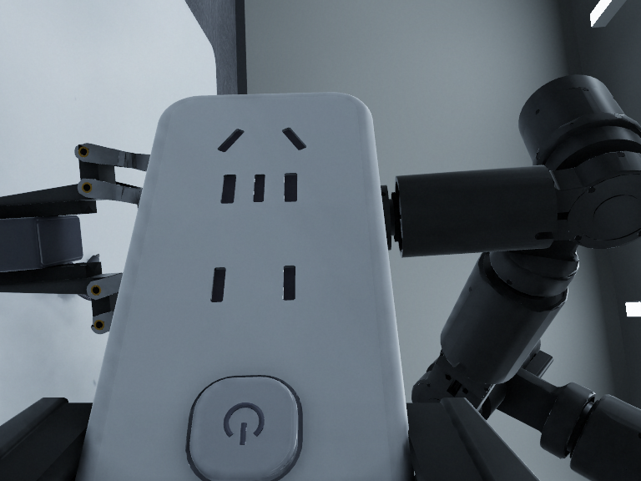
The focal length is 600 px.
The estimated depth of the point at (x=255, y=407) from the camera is 9.2 centimeters.
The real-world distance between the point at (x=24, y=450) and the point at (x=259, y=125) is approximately 8.1 centimeters.
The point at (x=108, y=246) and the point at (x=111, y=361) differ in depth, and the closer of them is the point at (x=111, y=361).
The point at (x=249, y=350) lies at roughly 10.1 centimeters from the camera.
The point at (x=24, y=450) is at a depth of 8.7 centimeters.
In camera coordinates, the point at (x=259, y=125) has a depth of 13.7 centimeters.
